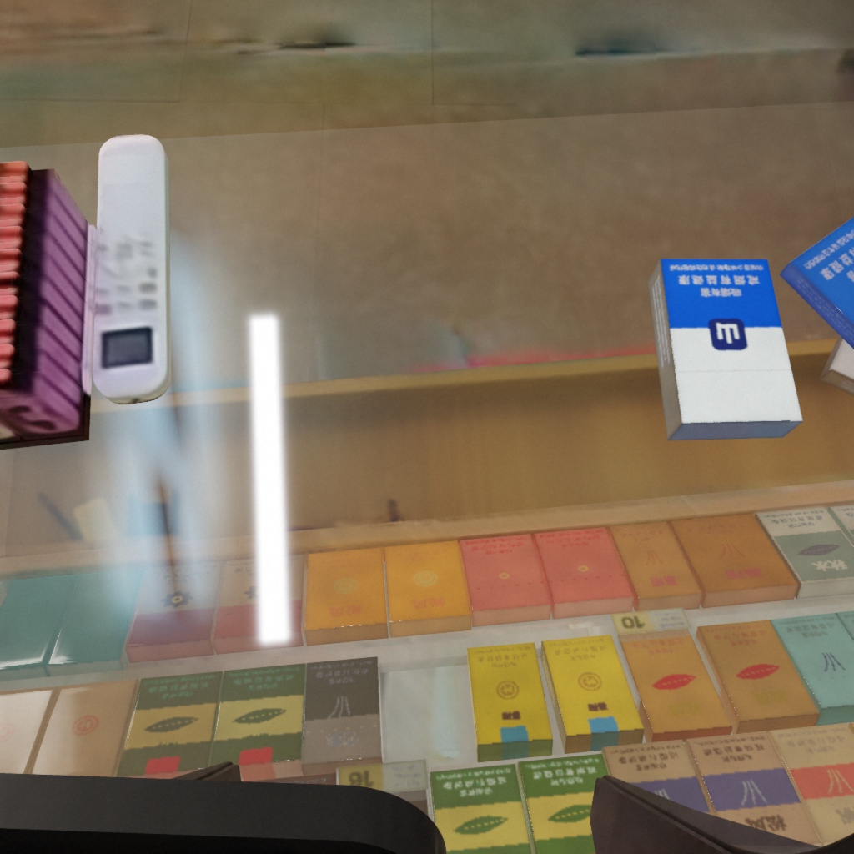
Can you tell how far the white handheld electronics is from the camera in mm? 374
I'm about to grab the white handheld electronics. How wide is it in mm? 34
